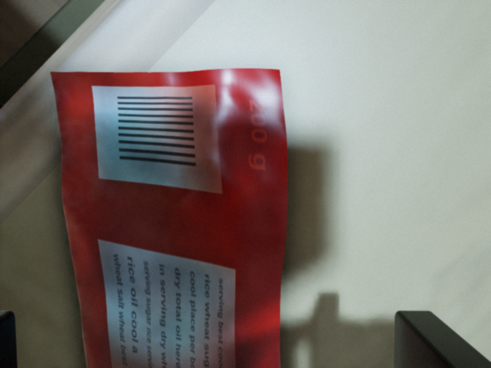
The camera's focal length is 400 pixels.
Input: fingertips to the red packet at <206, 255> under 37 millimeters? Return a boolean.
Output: true
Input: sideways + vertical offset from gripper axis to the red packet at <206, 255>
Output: left 3 millimeters and up 15 millimeters
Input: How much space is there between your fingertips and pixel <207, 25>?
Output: 96 millimeters
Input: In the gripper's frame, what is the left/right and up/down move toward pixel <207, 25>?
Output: left 4 millimeters and up 86 millimeters
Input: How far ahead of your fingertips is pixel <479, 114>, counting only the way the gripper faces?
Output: 49 millimeters
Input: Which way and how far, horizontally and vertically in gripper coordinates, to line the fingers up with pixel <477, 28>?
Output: right 88 millimeters and up 87 millimeters
